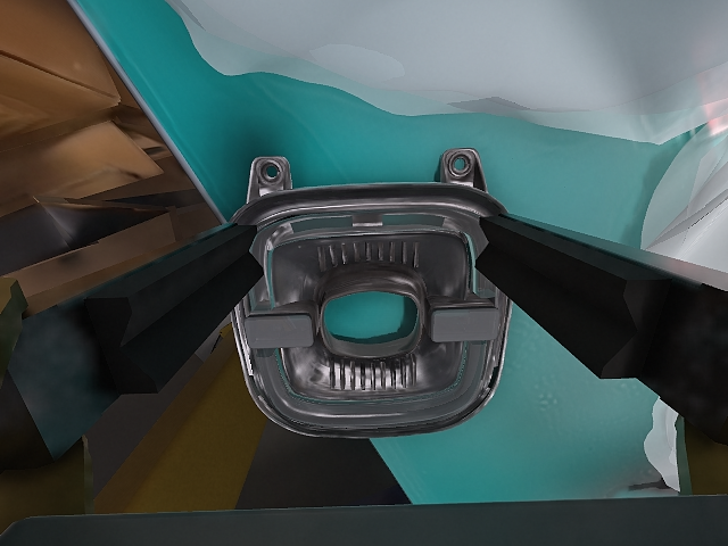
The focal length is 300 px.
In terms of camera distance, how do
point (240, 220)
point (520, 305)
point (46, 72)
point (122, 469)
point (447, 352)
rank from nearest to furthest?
point (520, 305), point (240, 220), point (447, 352), point (46, 72), point (122, 469)

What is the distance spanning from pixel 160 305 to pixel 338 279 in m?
0.081

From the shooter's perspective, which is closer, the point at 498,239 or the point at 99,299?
the point at 99,299

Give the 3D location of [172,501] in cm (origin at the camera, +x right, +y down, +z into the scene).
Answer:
(-27.0, 32.1, 42.7)

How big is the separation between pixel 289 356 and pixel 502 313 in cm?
10.1

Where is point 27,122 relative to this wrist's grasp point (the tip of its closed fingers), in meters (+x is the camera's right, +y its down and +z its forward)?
(-0.435, -0.179, 0.259)

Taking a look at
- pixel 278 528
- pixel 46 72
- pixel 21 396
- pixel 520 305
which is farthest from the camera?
pixel 46 72

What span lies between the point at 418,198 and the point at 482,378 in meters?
0.090

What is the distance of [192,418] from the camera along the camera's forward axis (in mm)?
528

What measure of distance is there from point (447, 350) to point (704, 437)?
0.102 m

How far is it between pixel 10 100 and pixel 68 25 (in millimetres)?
109

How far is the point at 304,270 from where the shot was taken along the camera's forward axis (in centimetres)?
13.5

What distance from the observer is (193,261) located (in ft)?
0.234

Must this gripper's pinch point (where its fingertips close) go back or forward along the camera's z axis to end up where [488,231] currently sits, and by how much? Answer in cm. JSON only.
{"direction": "back", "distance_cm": 2.4}

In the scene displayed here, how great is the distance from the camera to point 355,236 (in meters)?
0.121

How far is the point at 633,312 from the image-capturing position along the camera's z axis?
53mm

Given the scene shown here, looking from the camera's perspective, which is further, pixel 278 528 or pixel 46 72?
pixel 46 72

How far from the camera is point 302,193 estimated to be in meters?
0.113

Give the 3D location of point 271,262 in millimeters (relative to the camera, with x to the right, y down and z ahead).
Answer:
(-39, -5, 127)

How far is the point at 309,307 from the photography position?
134mm

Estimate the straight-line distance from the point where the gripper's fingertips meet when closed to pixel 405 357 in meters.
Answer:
0.064

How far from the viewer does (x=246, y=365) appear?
144 millimetres

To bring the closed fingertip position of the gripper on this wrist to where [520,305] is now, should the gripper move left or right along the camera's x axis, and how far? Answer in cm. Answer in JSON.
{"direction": "right", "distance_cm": 4.3}

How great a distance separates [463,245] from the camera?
0.124 meters

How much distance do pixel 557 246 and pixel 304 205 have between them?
0.272 ft

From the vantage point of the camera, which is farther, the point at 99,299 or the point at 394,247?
the point at 394,247

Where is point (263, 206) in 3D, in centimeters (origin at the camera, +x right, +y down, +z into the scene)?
(-3.9, -2.5, 11.6)
